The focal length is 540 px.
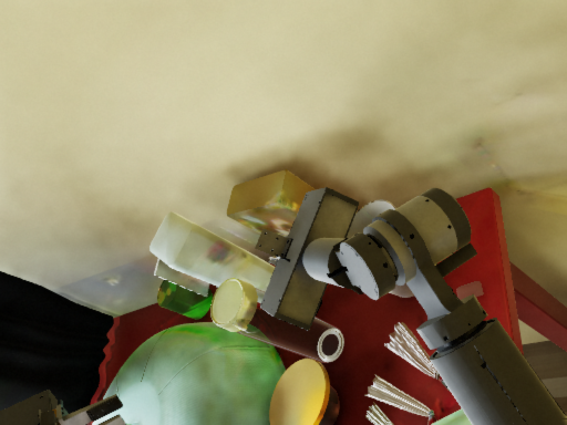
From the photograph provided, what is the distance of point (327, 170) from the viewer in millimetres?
883

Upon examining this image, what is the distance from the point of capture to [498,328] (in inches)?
17.27

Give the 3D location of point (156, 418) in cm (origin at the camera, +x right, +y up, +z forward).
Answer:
(-22.6, -36.9, 97.1)

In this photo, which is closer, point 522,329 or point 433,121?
point 433,121

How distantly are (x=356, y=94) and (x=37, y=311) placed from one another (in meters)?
1.072

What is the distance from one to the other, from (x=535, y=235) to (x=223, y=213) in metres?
0.584

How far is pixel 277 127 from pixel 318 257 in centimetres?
31.7

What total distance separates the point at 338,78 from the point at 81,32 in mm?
324

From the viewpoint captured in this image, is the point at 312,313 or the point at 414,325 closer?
the point at 312,313

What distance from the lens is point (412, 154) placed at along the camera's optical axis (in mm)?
829

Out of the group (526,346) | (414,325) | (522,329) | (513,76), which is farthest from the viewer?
(526,346)

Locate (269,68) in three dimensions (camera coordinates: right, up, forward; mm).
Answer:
(-18, 185, 696)

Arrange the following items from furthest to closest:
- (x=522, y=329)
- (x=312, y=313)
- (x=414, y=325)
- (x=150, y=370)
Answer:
(x=522, y=329) → (x=150, y=370) → (x=414, y=325) → (x=312, y=313)

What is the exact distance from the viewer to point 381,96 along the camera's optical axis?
726mm

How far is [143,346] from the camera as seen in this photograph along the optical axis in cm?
113.7

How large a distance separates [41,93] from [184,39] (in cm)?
24.9

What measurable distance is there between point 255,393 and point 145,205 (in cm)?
39.8

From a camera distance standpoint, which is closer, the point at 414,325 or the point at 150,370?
the point at 414,325

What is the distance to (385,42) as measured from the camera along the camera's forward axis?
0.647m

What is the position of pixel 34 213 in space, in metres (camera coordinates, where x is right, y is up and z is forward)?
(-0.493, -0.001, 1.080)

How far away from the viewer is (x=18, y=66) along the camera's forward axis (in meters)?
0.727

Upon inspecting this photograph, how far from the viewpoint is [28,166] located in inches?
36.84

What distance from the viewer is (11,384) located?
1.280 m
